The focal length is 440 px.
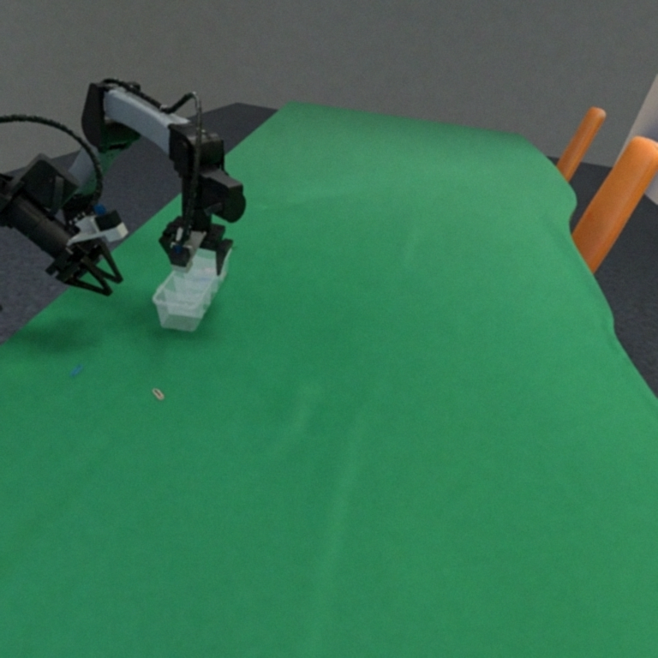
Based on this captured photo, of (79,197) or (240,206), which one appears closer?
(240,206)

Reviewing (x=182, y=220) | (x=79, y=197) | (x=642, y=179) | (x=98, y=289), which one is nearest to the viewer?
(x=98, y=289)

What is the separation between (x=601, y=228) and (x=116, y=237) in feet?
5.803

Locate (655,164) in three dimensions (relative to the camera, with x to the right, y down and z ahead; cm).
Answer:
(108.8, -54.8, 148.0)

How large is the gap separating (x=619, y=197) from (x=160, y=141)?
1.689 m

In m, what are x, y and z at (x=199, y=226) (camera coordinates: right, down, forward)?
(-0.251, -0.198, 0.857)

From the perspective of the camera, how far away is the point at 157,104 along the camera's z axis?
79.6 centimetres

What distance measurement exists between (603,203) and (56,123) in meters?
1.951

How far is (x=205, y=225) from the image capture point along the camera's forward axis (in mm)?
863

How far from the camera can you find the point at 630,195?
1.561 meters

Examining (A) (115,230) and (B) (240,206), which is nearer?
(A) (115,230)

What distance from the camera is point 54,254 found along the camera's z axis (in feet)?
2.479

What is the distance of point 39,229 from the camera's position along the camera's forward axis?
0.735 m

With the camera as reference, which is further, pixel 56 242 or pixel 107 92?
pixel 107 92

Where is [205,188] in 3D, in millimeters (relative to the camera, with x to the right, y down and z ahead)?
(-223, -253, 797)

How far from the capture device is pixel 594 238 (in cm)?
179.5

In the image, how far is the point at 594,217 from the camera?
1888 millimetres

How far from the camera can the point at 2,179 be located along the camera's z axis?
734 millimetres

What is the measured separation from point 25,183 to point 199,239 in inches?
11.12

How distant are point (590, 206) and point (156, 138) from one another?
188.0 centimetres

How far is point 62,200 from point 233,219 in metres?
0.280

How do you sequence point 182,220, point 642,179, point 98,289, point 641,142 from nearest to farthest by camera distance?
1. point 98,289
2. point 182,220
3. point 642,179
4. point 641,142

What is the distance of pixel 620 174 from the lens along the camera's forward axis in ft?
5.808
